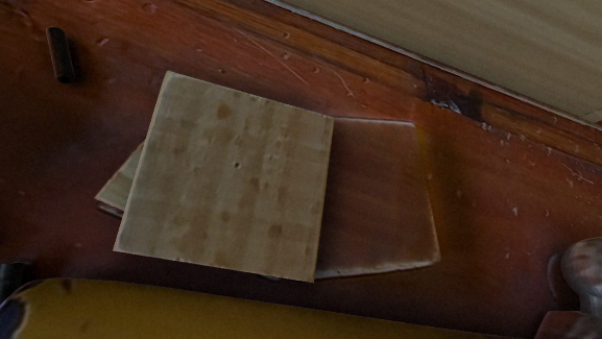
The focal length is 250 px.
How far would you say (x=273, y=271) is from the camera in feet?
0.229

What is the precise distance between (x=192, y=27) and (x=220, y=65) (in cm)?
1.9

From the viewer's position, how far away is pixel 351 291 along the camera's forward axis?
84mm

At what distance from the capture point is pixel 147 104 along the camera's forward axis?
0.086m

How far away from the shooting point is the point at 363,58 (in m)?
0.112

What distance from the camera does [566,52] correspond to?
104mm

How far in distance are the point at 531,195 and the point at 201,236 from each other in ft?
0.445

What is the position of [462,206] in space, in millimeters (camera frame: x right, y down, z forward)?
(65, 15, 103)

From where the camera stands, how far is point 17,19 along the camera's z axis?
8.4 cm

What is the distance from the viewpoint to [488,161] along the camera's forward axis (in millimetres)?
112

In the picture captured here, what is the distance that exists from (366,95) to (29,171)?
0.388ft

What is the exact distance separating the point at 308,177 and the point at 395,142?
0.046 meters

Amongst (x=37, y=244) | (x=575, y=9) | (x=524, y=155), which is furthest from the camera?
(x=524, y=155)

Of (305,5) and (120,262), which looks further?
(305,5)

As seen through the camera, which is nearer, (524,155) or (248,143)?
(248,143)

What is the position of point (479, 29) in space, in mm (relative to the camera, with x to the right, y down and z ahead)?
(71, -55, 103)

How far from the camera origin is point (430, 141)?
10.8 centimetres

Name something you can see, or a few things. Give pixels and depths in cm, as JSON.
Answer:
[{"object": "wooden block", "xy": [224, 186], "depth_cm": 7.3}]
